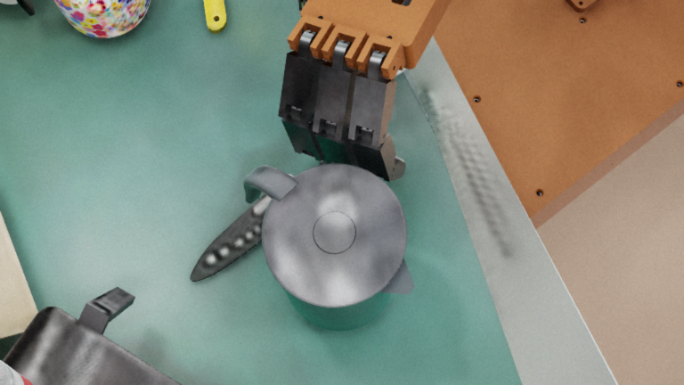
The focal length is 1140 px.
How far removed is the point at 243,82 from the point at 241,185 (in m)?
0.126

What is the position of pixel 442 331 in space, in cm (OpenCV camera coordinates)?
(10.8, 14.9, 122.7)

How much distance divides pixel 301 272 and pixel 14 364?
0.293 meters

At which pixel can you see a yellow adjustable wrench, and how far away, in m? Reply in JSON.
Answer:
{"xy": [212, 9], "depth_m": 1.341}

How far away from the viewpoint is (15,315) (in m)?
1.168

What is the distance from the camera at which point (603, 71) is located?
1.776 meters

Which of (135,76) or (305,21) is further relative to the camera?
(135,76)

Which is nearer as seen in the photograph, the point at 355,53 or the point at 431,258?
the point at 355,53

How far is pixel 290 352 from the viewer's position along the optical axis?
122.2cm

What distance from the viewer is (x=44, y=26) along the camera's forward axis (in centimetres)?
134.6

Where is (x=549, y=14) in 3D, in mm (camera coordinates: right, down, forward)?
(328, -282, 1807)

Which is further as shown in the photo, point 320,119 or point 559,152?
point 559,152

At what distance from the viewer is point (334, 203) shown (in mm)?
1078

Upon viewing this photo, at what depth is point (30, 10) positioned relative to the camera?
129.1cm

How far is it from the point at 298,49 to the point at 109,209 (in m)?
0.338

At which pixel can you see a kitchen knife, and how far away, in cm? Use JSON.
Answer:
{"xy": [242, 233], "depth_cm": 125.9}

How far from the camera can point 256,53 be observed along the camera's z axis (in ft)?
4.372

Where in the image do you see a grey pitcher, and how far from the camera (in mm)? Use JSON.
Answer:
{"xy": [321, 319], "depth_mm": 1152}

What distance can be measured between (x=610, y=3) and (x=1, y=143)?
994 mm

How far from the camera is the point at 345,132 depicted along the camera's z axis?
1.079 metres
